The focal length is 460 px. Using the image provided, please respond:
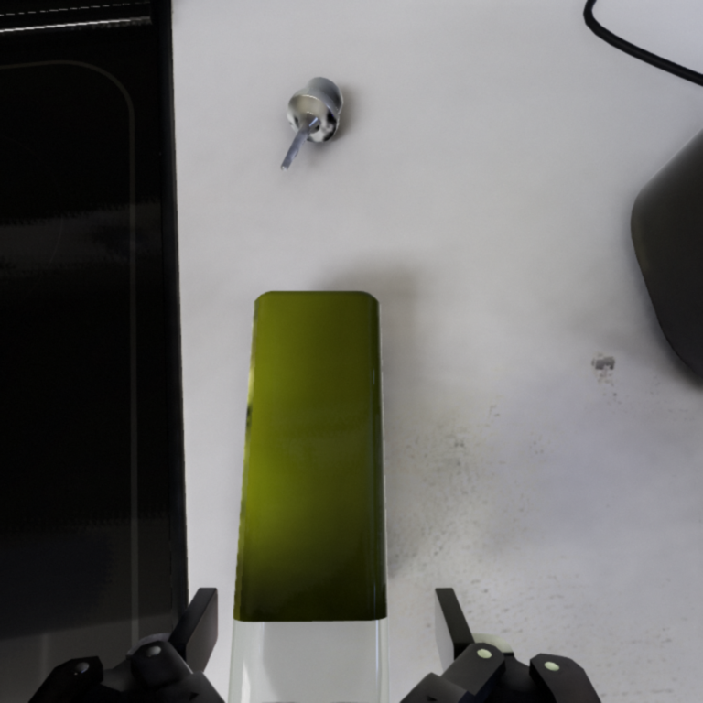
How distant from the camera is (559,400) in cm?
24.5

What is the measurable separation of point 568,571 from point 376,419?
126mm

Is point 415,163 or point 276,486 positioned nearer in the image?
point 276,486

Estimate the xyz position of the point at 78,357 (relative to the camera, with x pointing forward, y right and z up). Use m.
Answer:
(0.249, -0.148, -0.003)

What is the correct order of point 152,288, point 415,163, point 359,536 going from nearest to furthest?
point 359,536, point 152,288, point 415,163

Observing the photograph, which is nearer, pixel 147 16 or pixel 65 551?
pixel 65 551

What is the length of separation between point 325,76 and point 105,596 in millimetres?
330

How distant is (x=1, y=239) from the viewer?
0.885 ft

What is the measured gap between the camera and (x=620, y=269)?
270 mm

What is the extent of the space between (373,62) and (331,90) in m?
0.06

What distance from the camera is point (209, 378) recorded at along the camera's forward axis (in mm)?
246

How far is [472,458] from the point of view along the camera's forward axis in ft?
0.77

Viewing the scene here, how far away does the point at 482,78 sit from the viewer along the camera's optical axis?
313mm

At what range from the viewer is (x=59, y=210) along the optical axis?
0.28 metres

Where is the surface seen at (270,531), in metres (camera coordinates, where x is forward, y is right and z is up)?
(0.170, -0.030, -0.066)

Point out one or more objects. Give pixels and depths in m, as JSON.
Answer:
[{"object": "olive oil bottle", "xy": [282, 587], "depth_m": 0.164}]

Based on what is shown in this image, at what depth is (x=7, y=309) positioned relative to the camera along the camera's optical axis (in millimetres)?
257

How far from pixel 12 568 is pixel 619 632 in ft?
0.93
